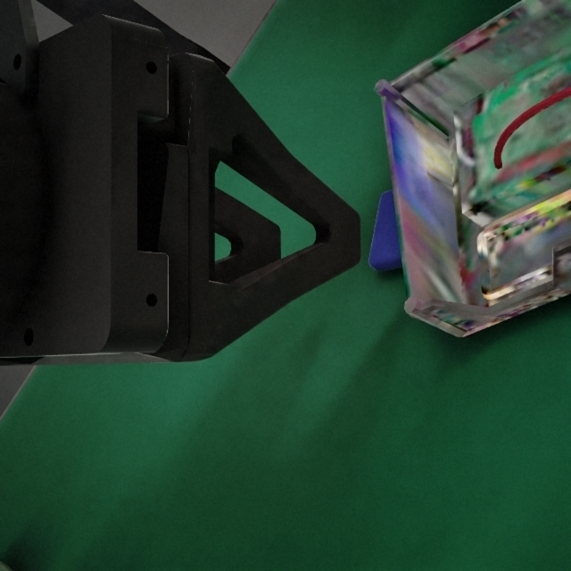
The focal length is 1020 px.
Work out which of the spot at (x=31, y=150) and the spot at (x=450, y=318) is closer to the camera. the spot at (x=31, y=150)
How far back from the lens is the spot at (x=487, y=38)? 28.7 cm
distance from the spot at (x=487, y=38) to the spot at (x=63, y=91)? 13.4 cm
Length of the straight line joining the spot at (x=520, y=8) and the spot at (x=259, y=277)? 10.7 cm
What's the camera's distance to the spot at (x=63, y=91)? 20.4 cm
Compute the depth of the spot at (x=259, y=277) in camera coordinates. 24.4 cm
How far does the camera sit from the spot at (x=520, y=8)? 27.8 cm
